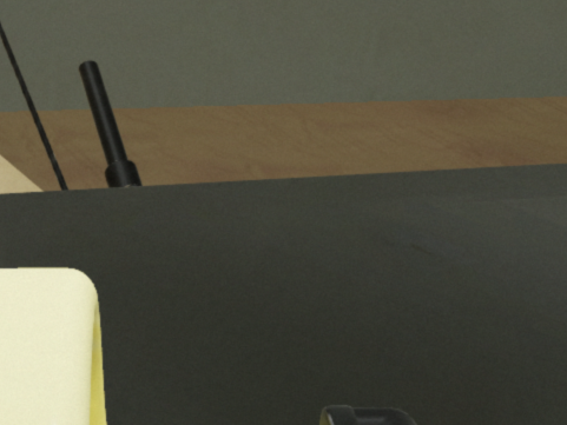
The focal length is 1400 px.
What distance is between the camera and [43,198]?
0.44m

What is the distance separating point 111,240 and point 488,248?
11.3 centimetres

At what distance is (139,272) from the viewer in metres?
0.39

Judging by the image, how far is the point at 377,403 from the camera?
0.34 metres

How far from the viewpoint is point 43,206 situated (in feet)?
1.42

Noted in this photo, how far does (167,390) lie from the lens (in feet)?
1.10

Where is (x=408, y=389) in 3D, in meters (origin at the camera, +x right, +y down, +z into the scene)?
(0.030, 0.043, 0.345)

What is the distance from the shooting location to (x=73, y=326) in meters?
0.10

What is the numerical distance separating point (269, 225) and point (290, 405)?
107 millimetres

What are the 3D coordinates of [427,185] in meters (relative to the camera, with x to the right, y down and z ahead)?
(0.048, -0.009, 0.472)

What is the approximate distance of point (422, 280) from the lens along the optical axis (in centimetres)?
40.3

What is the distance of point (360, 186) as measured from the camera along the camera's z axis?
467 millimetres

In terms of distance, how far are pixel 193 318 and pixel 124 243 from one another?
0.167 ft

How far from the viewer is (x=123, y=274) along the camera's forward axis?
391 mm

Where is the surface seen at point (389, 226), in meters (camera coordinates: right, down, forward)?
(0.033, 0.004, 0.437)
